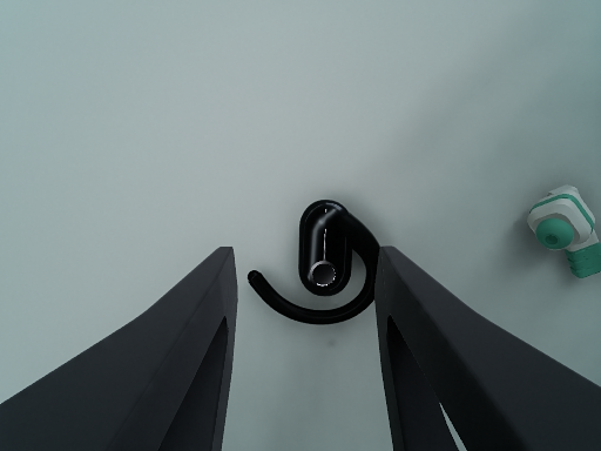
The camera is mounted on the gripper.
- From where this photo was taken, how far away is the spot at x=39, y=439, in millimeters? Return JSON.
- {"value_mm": 39}
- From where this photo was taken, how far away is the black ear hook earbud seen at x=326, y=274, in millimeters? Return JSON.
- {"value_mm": 140}
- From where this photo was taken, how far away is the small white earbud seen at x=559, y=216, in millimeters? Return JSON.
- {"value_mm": 122}
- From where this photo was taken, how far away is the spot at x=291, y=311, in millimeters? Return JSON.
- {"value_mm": 148}
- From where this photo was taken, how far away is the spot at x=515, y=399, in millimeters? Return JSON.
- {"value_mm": 44}
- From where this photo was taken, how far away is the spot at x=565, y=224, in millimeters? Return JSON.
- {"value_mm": 121}
